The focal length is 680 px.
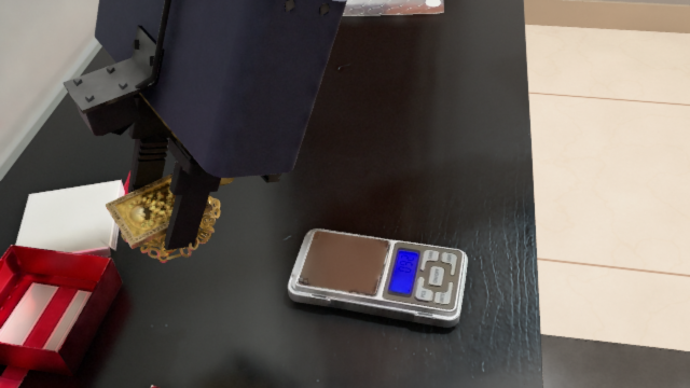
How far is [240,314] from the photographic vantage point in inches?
18.24

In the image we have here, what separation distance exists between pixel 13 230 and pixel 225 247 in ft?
0.557

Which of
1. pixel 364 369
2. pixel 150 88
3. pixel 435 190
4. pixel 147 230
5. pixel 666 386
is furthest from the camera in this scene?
pixel 666 386

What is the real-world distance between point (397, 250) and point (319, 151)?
142 millimetres

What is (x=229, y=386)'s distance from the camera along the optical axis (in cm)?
42.4

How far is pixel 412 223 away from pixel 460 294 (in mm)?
83

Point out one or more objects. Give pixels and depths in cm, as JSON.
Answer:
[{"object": "silver digital scale", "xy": [353, 283], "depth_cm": 45.7}]

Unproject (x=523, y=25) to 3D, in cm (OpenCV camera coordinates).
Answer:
(18.9, -17.8, 71.8)

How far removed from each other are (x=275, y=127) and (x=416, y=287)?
0.203 meters

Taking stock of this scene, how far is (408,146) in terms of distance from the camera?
0.584 m

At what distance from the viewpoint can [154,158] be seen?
386mm

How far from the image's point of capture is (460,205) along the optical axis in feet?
1.742

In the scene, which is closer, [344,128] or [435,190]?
[435,190]

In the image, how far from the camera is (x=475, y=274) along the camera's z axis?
1.580 ft

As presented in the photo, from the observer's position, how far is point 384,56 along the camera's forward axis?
684mm

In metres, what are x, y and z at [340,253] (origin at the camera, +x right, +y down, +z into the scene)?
(-0.003, 0.042, 0.477)

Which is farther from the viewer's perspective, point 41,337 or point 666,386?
point 666,386

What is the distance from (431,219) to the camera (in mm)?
521
